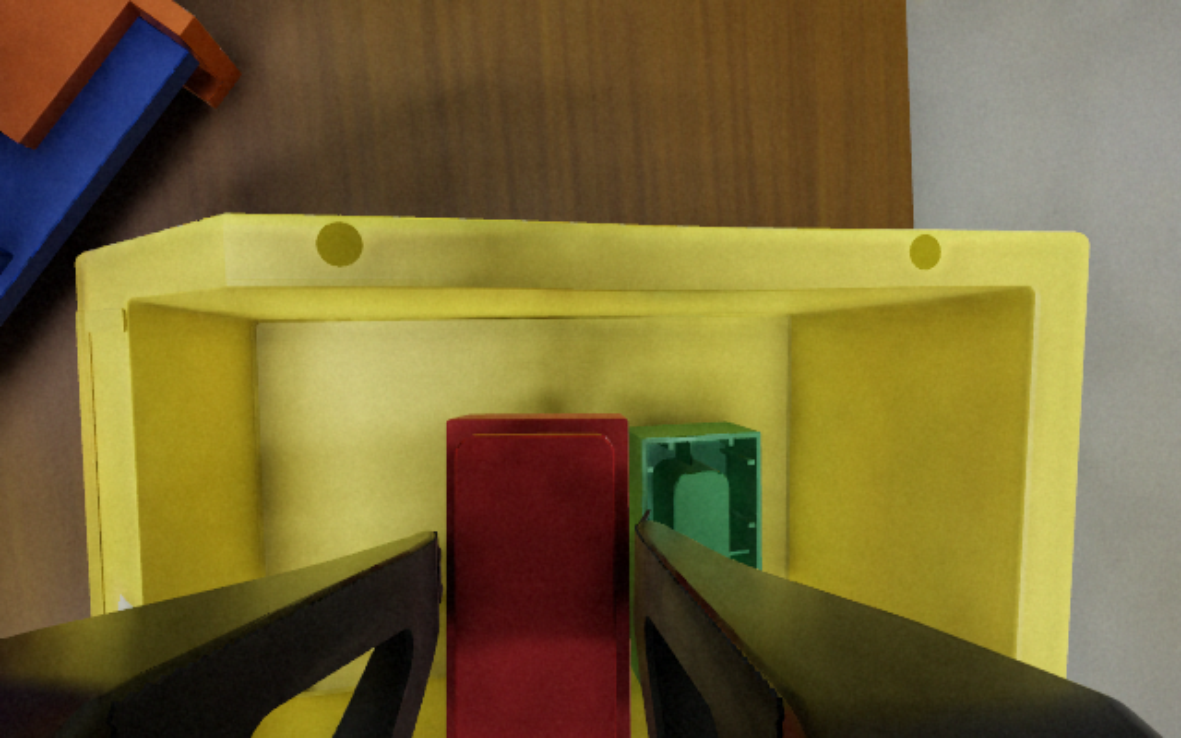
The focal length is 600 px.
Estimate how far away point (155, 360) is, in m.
0.105
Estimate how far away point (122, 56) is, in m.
0.119
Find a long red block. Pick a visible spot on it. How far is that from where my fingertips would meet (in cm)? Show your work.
Where the fingertips would meet: at (539, 559), depth ~ 10.4 cm
Long red block: at (567, 482), depth ~ 9.8 cm
Ahead = object depth - fingertip depth = 9.8 - 10.4 = -0.6 cm
Right of the fingertips ~ 0.5 cm
Down from the fingertips ~ -1.5 cm
Total distance = sqrt(ahead**2 + right**2 + down**2) = sqrt((-0.6)**2 + 0.5**2 + (-1.5)**2) = 1.7 cm
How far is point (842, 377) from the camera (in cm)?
15.1
